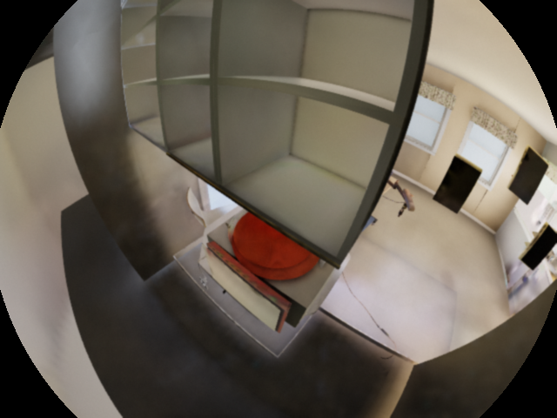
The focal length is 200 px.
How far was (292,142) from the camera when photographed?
656 mm

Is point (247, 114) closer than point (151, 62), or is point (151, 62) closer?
point (247, 114)

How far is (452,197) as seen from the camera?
0.588 metres

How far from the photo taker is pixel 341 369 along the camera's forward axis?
3.928 feet

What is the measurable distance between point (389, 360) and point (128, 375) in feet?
7.356

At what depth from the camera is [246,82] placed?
0.294 meters

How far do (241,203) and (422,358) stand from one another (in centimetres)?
217.6

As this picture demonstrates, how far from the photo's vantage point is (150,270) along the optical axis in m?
1.638

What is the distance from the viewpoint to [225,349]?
4.202ft

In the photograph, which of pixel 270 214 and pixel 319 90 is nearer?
pixel 319 90

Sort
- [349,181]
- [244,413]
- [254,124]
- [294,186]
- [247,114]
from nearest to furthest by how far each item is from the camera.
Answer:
[247,114] < [254,124] < [294,186] < [349,181] < [244,413]

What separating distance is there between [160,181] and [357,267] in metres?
2.091

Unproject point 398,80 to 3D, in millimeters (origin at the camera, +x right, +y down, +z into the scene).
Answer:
(291, -312, 354)

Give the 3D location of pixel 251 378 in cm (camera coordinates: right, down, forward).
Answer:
(-20.8, 128.3, 112.2)

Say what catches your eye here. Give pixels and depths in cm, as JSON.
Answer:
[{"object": "cream rectangular panel", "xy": [234, 286], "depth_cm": 84.6}, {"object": "round red disc", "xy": [298, 271], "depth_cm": 76.7}, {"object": "long reddish slab", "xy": [239, 269], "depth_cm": 73.0}]

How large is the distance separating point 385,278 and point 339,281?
0.567 metres

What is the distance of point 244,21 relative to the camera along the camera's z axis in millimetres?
281

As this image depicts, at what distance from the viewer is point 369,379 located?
1.106m
